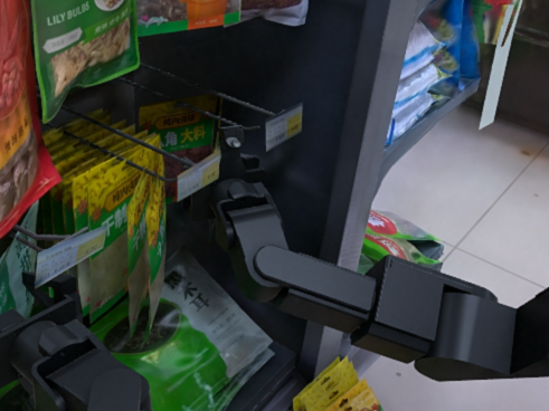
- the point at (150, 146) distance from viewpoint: 86 centimeters
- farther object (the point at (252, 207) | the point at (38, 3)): the point at (252, 207)
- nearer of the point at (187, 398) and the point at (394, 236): the point at (187, 398)
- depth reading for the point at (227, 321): 109 centimeters
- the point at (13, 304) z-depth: 80 centimeters
